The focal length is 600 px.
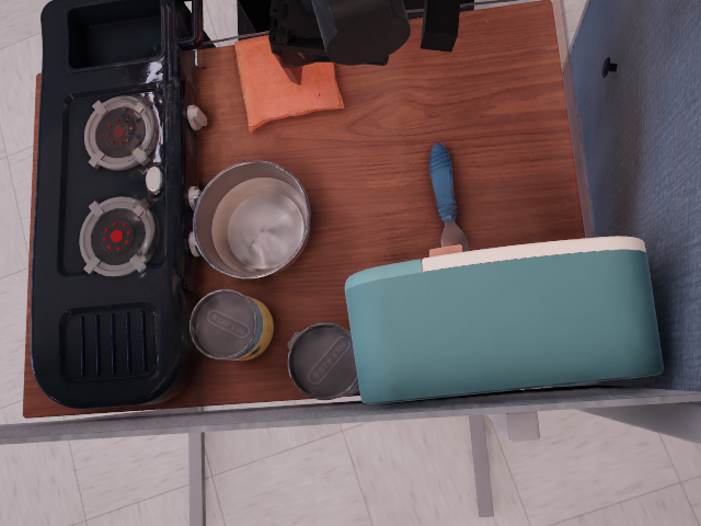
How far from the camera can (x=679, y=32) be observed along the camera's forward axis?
1.659 ft

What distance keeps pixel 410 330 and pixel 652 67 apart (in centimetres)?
37.5

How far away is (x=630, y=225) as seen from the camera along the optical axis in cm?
58.7

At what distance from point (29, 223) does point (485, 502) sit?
125.5 centimetres

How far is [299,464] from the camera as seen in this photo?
4.230ft

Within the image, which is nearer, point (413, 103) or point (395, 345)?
point (395, 345)

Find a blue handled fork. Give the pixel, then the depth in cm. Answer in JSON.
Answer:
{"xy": [449, 210], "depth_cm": 58.9}

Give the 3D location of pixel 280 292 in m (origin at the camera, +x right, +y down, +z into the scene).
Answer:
(-0.071, 0.030, 0.618)

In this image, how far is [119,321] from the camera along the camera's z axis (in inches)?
23.45

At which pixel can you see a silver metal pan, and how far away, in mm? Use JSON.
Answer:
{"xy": [273, 232], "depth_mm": 630}

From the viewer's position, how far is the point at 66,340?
601 millimetres

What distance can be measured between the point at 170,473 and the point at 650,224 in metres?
1.159

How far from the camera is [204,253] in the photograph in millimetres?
586

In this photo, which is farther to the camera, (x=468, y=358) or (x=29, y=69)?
(x=29, y=69)

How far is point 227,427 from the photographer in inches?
15.68

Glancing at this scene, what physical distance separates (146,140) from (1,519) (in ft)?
3.888

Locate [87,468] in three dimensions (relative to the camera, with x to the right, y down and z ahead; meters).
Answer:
(-0.594, 0.463, 1.365)

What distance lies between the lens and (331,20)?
0.373 meters

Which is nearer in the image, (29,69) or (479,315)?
(479,315)
